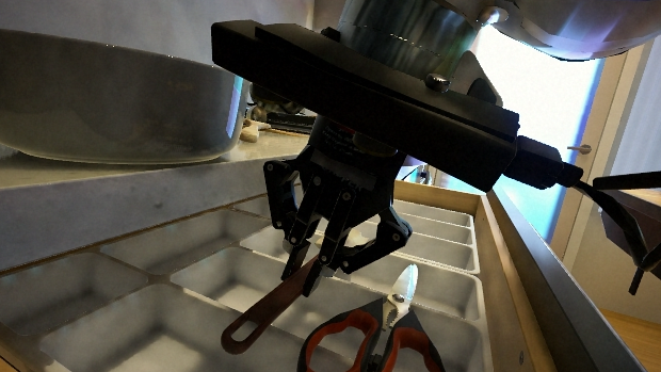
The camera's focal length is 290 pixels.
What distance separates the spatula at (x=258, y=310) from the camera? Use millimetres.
212 mm.
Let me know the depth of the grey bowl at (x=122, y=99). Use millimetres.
165 mm.
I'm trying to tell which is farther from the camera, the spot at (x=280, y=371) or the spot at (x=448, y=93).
The spot at (x=280, y=371).
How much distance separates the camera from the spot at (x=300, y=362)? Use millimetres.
170 mm.
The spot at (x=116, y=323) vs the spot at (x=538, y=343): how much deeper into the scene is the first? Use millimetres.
62 mm.
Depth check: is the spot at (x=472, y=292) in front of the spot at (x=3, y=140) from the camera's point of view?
Nope.
